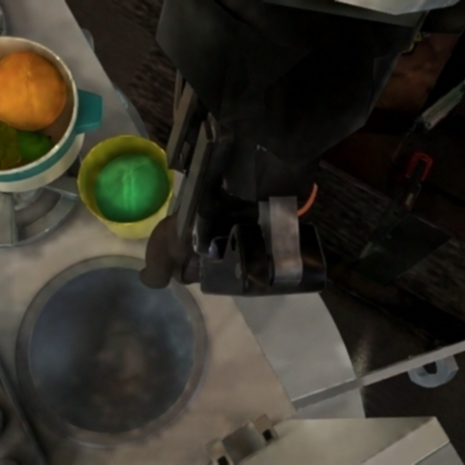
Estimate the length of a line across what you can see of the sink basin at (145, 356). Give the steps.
Actual size ≈ 16.6 cm
Edges: (30, 302), (191, 403)
Size in pixels = √((191 - 30)² + (403 - 302)²) = 190 px
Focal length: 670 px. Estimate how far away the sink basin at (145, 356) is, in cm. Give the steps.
Depth = focal length × actual size / size in pixels = 670 × 16.6 / 190 = 58.5 cm
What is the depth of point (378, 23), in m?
0.159
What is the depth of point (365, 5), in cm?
14.3
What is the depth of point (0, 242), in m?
0.576
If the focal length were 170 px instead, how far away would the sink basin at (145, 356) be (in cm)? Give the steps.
Depth = focal length × actual size / size in pixels = 170 × 16.6 / 190 = 14.9 cm
